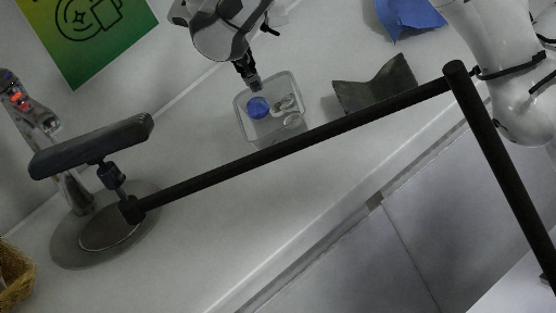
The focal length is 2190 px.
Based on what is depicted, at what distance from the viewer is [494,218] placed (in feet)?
12.122

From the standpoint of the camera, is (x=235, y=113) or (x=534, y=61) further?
(x=235, y=113)

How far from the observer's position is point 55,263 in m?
3.733

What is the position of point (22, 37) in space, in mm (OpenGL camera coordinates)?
(-442, 205, -3786)

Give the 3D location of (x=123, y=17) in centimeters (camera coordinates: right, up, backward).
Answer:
(-27.4, 24.5, -387.8)

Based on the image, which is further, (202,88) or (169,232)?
(202,88)

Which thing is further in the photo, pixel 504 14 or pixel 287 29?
pixel 287 29

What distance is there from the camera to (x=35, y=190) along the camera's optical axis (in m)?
3.884

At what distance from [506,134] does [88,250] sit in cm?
90.8

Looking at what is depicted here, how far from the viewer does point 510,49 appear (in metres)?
3.074

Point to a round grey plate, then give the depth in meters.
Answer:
(102, 228), 3.739 meters

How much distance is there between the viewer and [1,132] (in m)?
3.817

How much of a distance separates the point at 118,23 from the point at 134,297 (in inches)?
22.29

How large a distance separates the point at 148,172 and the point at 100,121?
5.95 inches

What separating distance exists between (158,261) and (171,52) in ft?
1.637

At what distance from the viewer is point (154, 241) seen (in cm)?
365.4

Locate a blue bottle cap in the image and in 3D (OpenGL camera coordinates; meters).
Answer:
(258,107), at (-0.033, 0.085, -3.783)

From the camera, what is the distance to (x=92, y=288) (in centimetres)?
362.8

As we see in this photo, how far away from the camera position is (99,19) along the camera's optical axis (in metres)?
3.854
